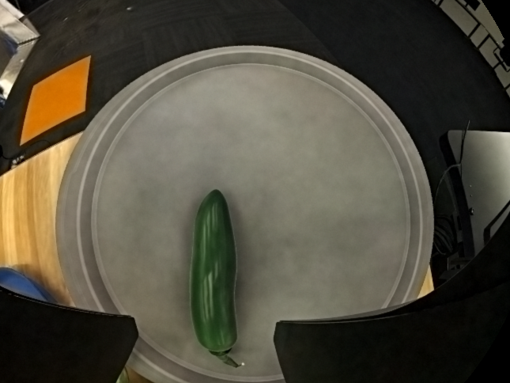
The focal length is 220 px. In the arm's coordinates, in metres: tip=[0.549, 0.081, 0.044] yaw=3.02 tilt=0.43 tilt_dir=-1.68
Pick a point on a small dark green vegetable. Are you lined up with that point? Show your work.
Small dark green vegetable: at (216, 321)
Going straight down, the gripper lands at: (210, 307)
Gap right in the picture ≈ 0.003 m
Gap up in the picture ≈ -0.009 m
Picture right, in the arm's axes = (cos(yaw), sin(yaw)) = (cos(3.02), sin(3.02)) = (-0.993, 0.121)
Picture up, in the arm's axes = (-sin(yaw), cos(yaw)) = (-0.121, -0.993)
Move = gap right × picture right + gap up × picture up = 0.003 × (-0.993, 0.121) + (-0.009) × (-0.121, -0.993) = (-0.002, 0.009) m
Target = tip + move = (0.549, 0.081) + (-0.002, 0.009) = (0.547, 0.090) m
Length of the move = √((-0.002)² + 0.009²) = 0.009 m
Lined up (within 0.02 m)? 0.009 < 0.02, so yes
